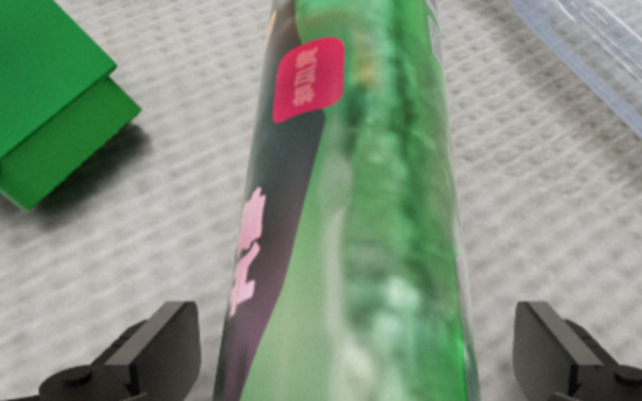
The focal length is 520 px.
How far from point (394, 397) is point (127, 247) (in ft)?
0.417

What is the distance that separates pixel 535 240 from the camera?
7.11 inches

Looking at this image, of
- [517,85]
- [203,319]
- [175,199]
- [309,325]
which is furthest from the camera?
[517,85]

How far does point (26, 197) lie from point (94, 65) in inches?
2.02

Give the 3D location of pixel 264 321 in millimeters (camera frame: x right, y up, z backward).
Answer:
(-12, -25, -110)

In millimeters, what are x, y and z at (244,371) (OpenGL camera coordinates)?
(-15, -35, -107)

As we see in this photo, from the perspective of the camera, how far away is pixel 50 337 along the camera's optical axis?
174mm

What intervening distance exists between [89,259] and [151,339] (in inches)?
3.39

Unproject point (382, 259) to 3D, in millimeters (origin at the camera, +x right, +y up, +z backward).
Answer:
(14, -13, -112)

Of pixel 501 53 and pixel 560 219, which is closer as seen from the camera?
pixel 560 219

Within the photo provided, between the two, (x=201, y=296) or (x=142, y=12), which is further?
(x=142, y=12)

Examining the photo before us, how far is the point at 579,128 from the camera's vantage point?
208 millimetres

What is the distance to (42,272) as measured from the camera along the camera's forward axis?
18.8 centimetres

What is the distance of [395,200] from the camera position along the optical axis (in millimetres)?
121

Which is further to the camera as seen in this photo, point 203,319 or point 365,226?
point 203,319

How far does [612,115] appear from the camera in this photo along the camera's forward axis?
210mm

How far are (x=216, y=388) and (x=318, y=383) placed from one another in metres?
0.033

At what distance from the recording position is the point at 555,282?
171 mm

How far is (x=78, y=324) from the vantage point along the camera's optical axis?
0.578ft

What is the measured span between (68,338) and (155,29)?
0.493 feet

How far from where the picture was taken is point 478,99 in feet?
0.720

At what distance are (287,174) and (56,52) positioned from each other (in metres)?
0.110

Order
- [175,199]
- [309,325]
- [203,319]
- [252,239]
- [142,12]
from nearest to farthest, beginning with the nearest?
[309,325]
[252,239]
[203,319]
[175,199]
[142,12]
